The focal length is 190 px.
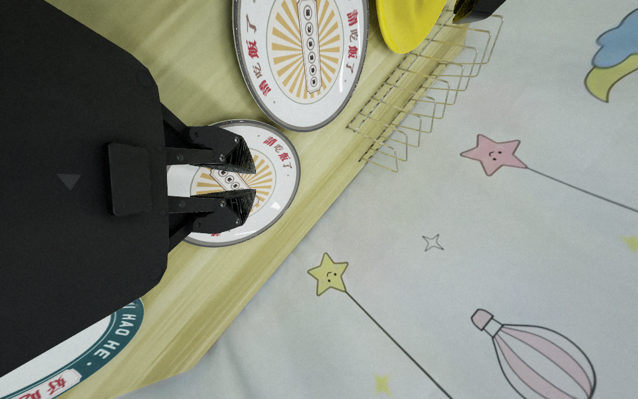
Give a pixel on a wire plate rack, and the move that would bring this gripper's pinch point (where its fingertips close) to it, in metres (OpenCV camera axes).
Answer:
(444, 63), offset (0.353, -0.285, 0.221)

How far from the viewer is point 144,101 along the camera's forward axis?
0.205 feet

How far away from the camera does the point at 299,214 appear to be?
380mm

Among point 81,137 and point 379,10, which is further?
point 379,10

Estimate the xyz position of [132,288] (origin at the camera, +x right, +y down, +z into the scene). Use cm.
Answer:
(-6.1, 2.9, 6.1)

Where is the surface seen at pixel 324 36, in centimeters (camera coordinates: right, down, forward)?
(0.6, -19.1, 22.0)

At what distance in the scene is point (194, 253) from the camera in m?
0.262

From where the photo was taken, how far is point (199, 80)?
17.0 centimetres

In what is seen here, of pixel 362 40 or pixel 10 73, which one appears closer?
pixel 10 73

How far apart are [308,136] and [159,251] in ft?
0.824

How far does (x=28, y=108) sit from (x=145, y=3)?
0.158 meters

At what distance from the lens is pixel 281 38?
192 millimetres

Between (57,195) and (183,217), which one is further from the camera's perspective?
(183,217)

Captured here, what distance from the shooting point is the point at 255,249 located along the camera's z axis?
0.346m

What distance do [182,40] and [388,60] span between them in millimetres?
303

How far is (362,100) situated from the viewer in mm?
328

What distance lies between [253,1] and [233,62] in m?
0.049

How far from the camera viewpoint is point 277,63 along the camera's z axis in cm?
20.1
